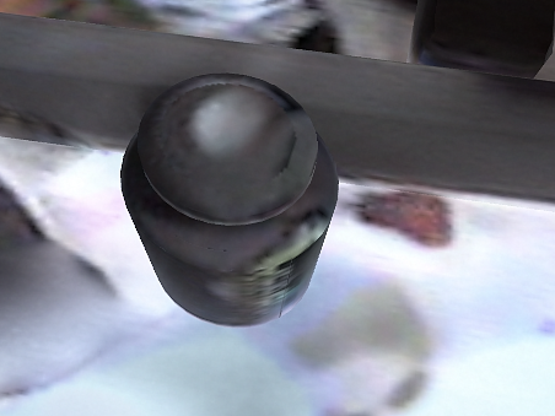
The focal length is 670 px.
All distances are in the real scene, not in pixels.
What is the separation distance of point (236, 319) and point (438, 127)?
0.081 metres

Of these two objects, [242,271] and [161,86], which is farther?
[161,86]

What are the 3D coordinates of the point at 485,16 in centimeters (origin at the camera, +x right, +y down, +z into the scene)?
(6.2, -5.7, 20.2)

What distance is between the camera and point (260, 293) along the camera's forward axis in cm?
17.2

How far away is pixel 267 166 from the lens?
0.137 metres

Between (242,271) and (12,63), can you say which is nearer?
(242,271)

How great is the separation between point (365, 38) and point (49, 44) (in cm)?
11.2

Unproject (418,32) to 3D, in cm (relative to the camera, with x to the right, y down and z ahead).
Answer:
(4.5, -5.6, 21.6)

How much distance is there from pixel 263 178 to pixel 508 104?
0.090 m

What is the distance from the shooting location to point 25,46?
0.192m

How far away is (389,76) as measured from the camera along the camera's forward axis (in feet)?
0.631

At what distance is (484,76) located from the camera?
0.194 metres

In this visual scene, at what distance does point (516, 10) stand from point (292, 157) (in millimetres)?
107

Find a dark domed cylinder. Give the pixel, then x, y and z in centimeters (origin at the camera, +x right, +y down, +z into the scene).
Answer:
(271,185), at (-0.1, -0.4, 13.6)

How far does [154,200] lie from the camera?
15.1 centimetres

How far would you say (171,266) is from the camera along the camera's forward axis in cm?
16.2

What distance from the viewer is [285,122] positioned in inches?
5.55

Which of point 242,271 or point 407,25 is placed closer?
point 242,271
